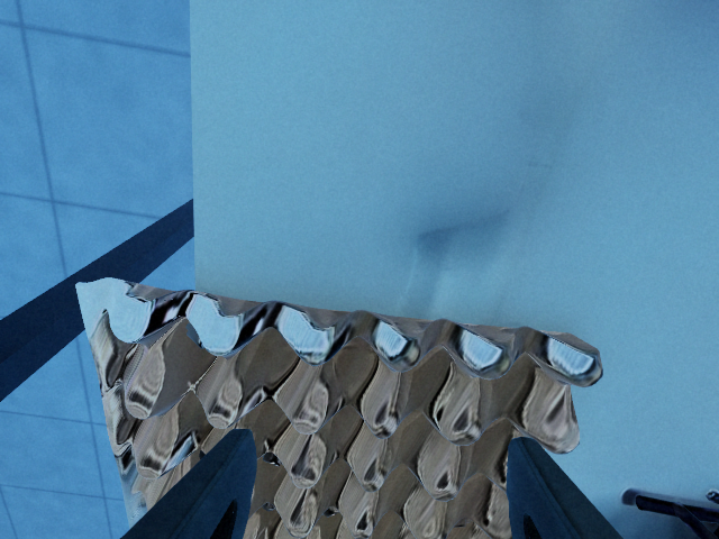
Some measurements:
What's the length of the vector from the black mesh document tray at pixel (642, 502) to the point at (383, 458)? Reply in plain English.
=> 226 mm or so.
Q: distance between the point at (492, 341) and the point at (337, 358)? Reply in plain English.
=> 102 mm or so.
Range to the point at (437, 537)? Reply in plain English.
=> It's 282 mm away.
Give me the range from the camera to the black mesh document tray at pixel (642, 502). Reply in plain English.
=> 319 mm.
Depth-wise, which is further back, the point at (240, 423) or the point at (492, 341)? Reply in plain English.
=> My answer is the point at (240, 423).
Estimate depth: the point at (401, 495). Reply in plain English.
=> The point at (401, 495) sits about 304 mm away.
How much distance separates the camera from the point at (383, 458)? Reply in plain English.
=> About 269 mm.
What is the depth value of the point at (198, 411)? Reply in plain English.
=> It's roughly 286 mm from the lens.
